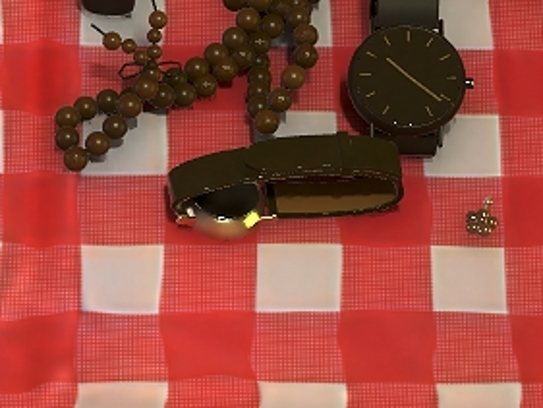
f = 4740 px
| 3D dist the dark brown looped band seen at column 217, row 205 to the brown bead necklace seen at column 254, row 6 | 0.07 m |
| the brown bead necklace seen at column 254, row 6 observed depth | 1.50 m |
| sensor-to-surface at column 428, row 91 distance | 1.48 m |
| lens-to-dark brown looped band seen at column 217, row 205 distance | 1.46 m |
